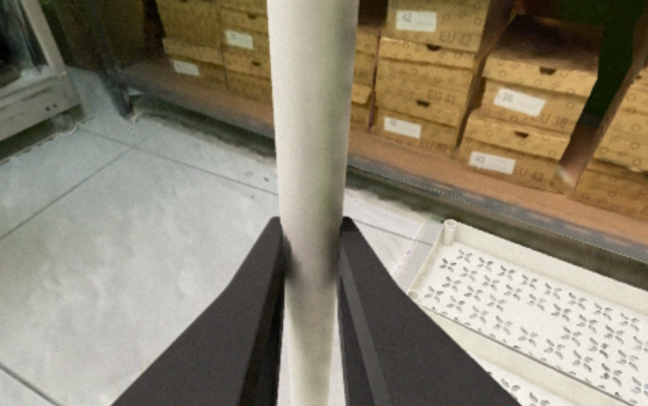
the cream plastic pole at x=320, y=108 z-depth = 7.1 cm
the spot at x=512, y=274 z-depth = 70.1 cm
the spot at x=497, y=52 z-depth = 65.2 cm
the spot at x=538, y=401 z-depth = 54.6 cm
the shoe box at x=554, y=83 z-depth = 61.4 cm
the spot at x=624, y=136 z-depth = 58.6 cm
